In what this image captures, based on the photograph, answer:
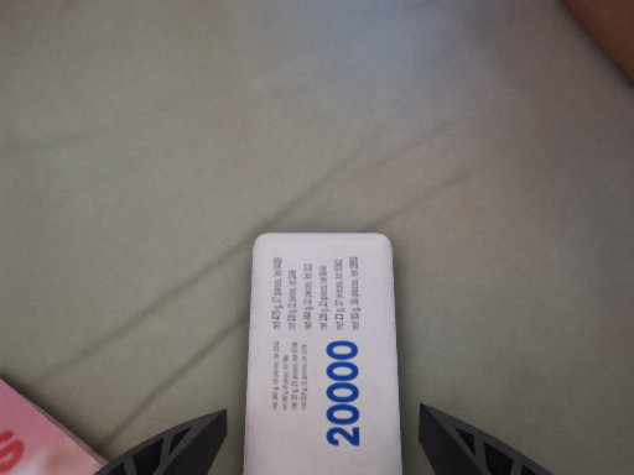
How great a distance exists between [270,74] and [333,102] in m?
0.04

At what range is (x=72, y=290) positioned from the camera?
0.19 m

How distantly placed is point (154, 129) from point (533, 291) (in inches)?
9.10

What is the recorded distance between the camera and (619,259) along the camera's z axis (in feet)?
0.64

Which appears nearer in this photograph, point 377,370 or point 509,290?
point 377,370

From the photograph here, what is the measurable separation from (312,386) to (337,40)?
0.20 meters

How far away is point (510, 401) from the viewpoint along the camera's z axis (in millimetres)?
178

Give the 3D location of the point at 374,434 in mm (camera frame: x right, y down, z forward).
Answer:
(24, 82, 150)

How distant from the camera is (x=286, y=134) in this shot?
0.693 feet

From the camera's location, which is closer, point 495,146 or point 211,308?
point 211,308

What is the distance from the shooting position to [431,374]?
0.18 metres

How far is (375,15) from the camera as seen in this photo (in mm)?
230

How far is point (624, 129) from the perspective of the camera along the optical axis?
0.693 ft

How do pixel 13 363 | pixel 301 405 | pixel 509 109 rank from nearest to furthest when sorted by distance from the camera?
pixel 301 405, pixel 13 363, pixel 509 109

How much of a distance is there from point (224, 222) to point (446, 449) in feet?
0.48

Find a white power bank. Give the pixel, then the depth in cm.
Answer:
(334,287), 16.4 cm

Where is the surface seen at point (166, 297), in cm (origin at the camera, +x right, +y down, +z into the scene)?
(-8.0, 3.2, 19.0)

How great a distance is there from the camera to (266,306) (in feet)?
0.53
